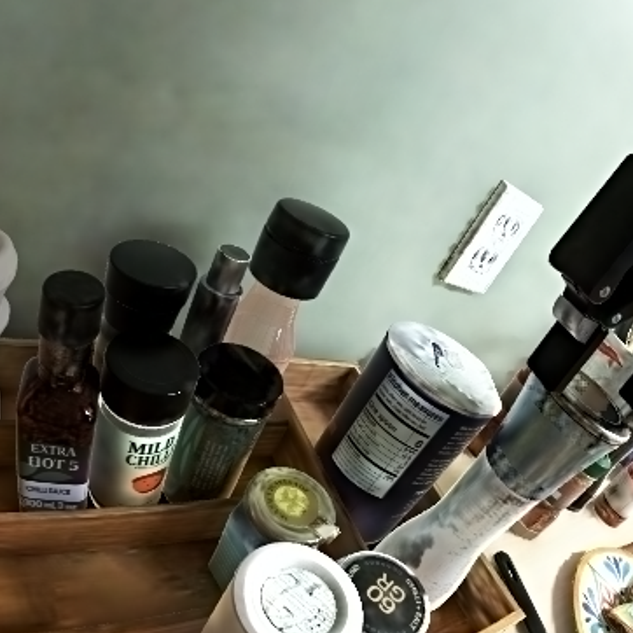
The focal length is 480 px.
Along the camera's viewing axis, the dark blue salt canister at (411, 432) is 263 mm out.
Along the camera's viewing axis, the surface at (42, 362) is 184 mm out.
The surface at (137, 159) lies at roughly 283 mm from the camera.
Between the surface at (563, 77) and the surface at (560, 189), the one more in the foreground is the surface at (563, 77).
